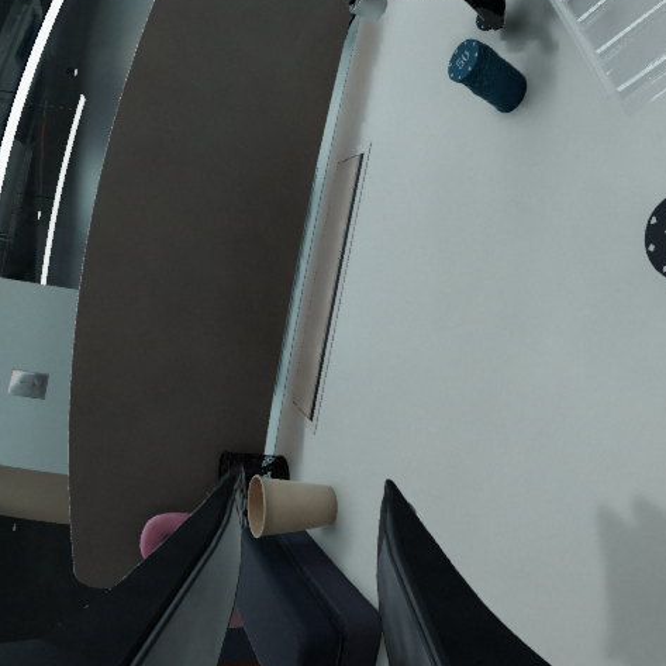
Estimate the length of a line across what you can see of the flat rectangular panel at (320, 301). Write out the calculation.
Physical span ~ 37.0 cm
Opposite edges: (300, 409), (348, 159)
Span in pixels = sqrt((348 - 300)**2 + (409 - 159)**2) = 255 px
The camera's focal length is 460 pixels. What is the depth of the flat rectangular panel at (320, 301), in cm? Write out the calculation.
Depth = focal length * physical span / span in pixels = 460 * 37.0 / 255 = 66.7 cm
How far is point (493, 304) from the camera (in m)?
0.337
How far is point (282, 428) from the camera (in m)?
0.731
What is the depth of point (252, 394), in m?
0.711
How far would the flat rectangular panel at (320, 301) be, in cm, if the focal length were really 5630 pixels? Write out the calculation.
Depth = focal length * physical span / span in pixels = 5630 * 37.0 / 255 = 816.9 cm
